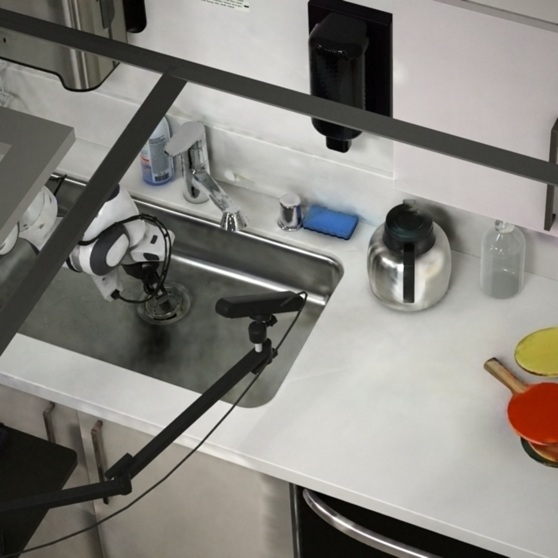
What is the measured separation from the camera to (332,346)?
420.0 centimetres

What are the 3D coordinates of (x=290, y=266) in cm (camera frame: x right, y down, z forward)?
(2.4, -2.6, 442.7)

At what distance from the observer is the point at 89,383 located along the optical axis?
4164 millimetres

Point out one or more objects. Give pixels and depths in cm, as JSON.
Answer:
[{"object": "steel carafe", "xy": [419, 287], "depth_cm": 419.0}, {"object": "blue sponge", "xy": [317, 221], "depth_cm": 439.7}, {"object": "black desk", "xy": [35, 493], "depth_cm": 399.1}, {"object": "chrome faucet", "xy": [192, 185], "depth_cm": 443.0}, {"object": "clear bottle", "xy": [509, 274], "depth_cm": 420.0}]

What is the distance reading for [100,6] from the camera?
13.401 feet

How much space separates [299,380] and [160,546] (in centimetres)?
55.2

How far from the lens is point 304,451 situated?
4036mm

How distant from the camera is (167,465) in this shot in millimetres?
4228

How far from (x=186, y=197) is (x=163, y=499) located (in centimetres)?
62.2

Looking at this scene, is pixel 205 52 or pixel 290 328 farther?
pixel 205 52

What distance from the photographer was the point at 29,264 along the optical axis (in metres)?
4.563

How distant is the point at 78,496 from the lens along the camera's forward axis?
356.7 cm

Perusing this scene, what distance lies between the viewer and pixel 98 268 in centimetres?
421.2

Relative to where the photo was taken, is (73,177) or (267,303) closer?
(267,303)

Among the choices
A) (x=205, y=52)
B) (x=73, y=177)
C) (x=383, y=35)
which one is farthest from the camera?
(x=73, y=177)

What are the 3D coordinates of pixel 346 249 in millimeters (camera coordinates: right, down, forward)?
(136, -58, 4366)

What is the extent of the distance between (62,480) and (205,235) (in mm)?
699

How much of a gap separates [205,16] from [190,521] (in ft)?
3.276
